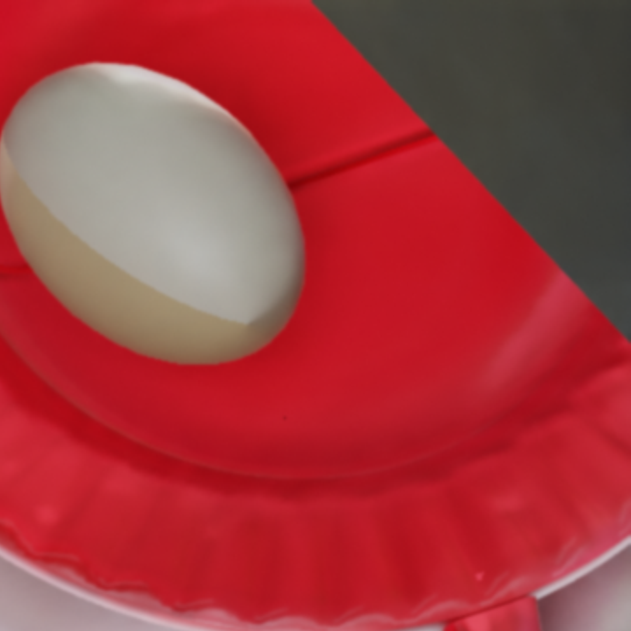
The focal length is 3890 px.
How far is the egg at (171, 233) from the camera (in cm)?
60.2
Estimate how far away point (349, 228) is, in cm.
61.6
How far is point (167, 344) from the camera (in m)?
0.58
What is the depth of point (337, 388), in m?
0.60
